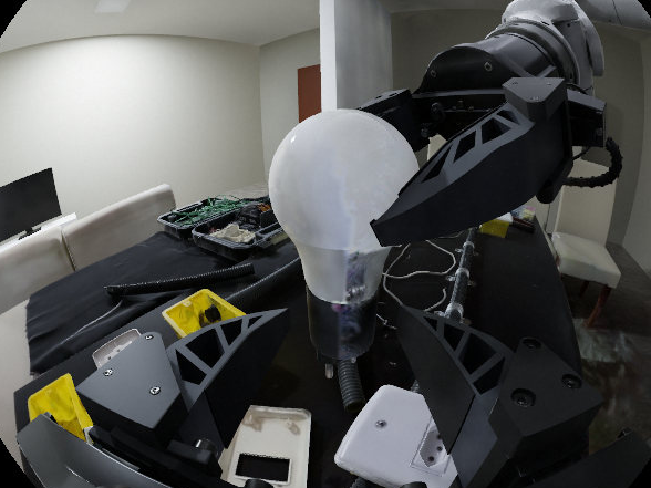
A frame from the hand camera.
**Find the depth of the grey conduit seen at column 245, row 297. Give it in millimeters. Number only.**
348

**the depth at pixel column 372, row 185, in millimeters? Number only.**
75

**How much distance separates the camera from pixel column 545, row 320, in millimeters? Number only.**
278

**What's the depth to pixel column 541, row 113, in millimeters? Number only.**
55

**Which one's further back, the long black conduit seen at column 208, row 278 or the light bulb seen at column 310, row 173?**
long black conduit

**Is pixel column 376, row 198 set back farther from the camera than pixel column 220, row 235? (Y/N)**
N

